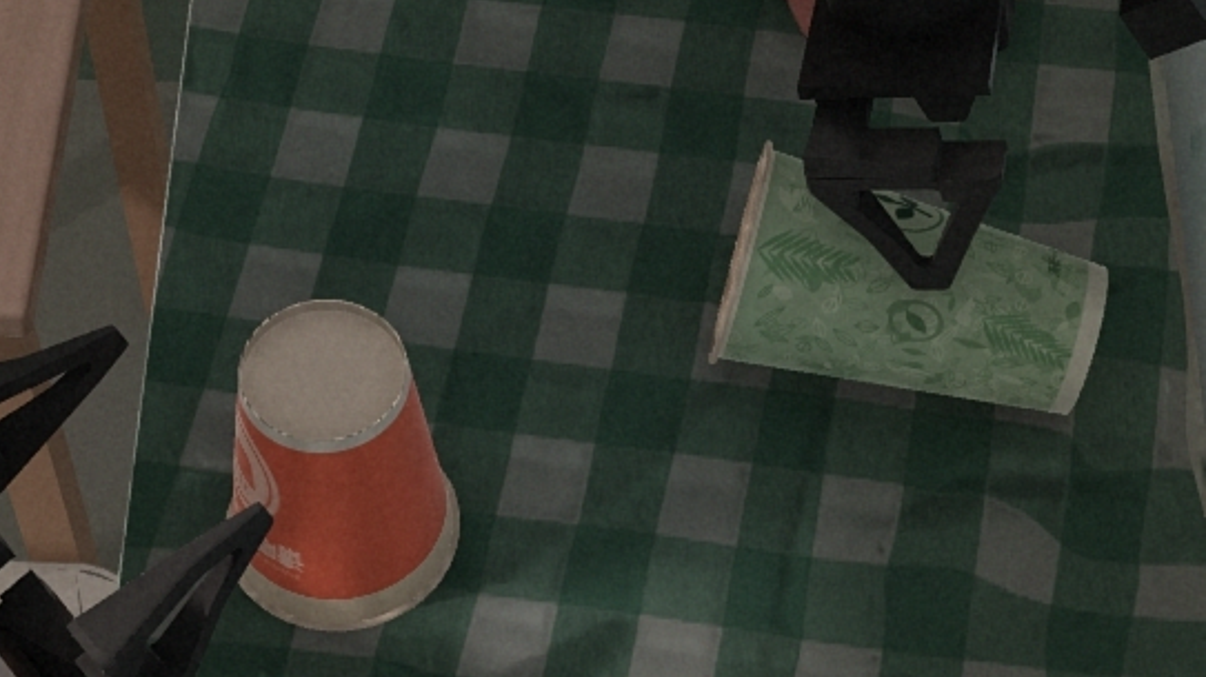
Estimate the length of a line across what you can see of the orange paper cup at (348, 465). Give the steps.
True span ~ 7.7 cm
Endpoints: (233, 465), (439, 465)
Apparent span = 439 - 233 = 206 px
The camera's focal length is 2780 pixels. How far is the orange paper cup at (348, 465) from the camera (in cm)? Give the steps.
Depth = focal length * true span / apparent span = 2780 * 7.7 / 206 = 103.9 cm
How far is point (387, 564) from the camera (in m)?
1.021
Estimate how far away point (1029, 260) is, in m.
1.051
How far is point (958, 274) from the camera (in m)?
1.042
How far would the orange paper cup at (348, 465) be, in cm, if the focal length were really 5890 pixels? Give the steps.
Depth = focal length * true span / apparent span = 5890 * 7.7 / 206 = 220.2 cm
